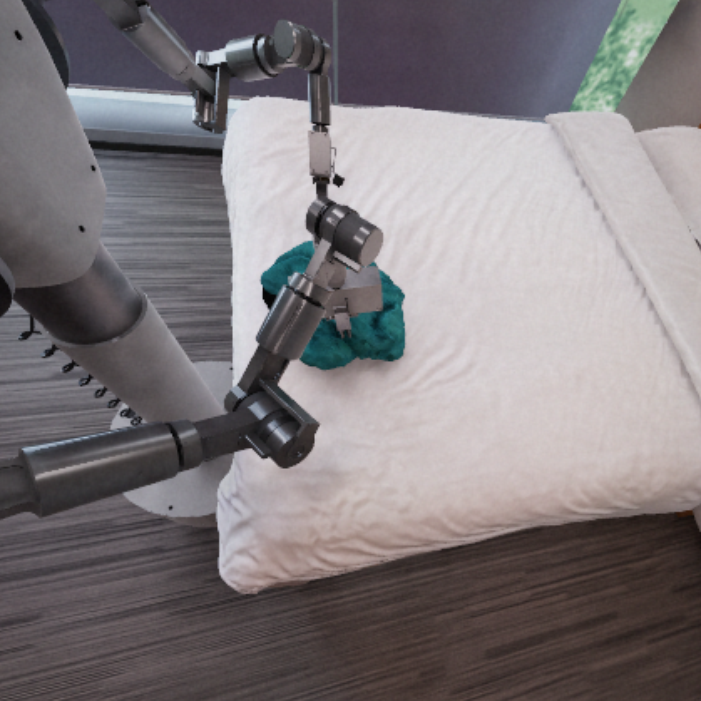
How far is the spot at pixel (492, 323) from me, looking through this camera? 42.2 in.
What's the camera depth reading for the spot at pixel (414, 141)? 58.5 in.
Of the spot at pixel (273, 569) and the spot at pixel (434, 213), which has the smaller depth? The spot at pixel (273, 569).
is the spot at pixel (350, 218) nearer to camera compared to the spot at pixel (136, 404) Yes.
